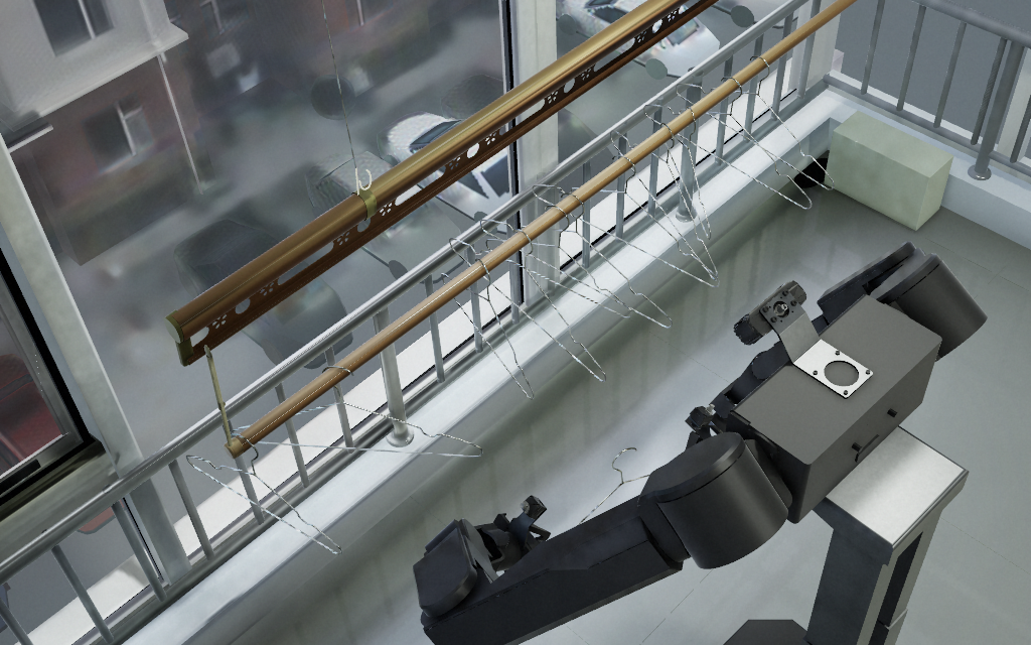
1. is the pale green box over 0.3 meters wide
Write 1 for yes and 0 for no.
0
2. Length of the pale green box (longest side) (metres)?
0.35 meters.
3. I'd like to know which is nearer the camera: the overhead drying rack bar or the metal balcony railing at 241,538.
The overhead drying rack bar.
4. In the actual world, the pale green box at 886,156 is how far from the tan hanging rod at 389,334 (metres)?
2.09 meters.
